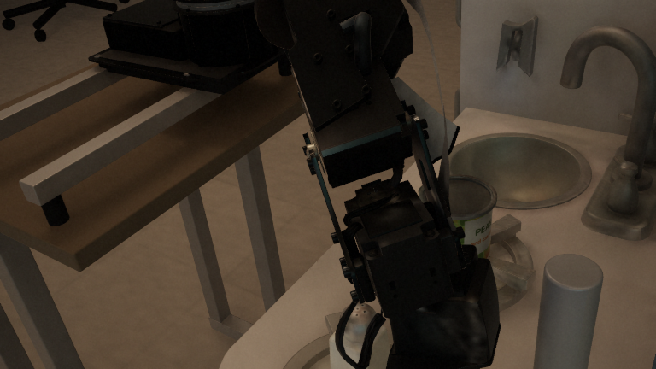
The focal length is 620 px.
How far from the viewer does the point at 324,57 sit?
0.786 ft

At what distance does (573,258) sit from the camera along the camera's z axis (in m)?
0.258

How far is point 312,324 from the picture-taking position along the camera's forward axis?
0.525 m

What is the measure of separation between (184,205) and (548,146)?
609mm

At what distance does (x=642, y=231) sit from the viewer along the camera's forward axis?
1.872 feet

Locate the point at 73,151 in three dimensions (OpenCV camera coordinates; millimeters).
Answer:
(-222, -29, 540)

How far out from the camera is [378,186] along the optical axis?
0.852 feet

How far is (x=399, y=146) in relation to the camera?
234mm

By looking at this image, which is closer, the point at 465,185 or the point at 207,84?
the point at 465,185

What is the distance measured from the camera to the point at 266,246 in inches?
39.01

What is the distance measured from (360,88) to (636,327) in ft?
1.234

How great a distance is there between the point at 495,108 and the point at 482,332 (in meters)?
0.603

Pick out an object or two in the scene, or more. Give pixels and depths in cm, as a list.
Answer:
- spout [647, 62]: 56.0 cm
- tap handle [617, 200]: 58.1 cm

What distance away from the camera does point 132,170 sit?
0.600 meters

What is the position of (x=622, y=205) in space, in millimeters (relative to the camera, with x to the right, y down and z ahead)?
(277, 20, 581)

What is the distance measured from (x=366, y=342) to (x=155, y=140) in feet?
1.465

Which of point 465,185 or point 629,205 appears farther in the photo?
point 629,205

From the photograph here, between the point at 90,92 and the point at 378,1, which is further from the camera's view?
the point at 90,92
